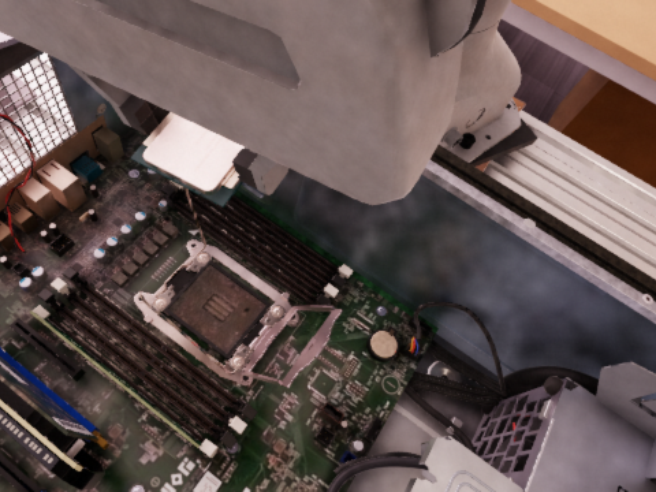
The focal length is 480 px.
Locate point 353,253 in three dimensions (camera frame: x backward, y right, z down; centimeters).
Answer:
(-37.1, 1.9, 0.6)

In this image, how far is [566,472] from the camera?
0.261 meters

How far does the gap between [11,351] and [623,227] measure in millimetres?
543

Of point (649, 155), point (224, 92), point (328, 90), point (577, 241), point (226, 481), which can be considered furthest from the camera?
point (649, 155)

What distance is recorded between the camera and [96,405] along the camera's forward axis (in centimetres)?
30.3

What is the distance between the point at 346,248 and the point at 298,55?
10.73 inches

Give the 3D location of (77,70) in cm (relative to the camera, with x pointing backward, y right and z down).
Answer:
(-19.2, -10.3, -7.2)

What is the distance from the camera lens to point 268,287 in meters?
0.363

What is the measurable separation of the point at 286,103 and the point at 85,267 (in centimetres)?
28.3

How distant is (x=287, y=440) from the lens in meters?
0.317

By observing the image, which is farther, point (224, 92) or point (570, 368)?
point (570, 368)

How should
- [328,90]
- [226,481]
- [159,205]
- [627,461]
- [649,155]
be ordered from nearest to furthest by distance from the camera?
[328,90]
[627,461]
[226,481]
[159,205]
[649,155]

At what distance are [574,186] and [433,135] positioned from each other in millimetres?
440

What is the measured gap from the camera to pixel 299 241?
15.32 inches

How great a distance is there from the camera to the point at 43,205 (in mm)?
338

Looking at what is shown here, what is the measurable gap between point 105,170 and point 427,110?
1.105 feet

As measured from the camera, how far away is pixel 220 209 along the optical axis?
1.250 feet

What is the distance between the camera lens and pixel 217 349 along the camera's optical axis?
33.1cm

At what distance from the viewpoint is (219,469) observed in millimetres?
301

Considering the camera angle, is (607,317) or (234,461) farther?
(234,461)

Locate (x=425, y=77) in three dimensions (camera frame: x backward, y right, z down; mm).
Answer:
(-105, 21, -36)

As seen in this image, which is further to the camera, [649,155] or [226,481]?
[649,155]

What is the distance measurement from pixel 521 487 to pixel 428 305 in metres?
0.130
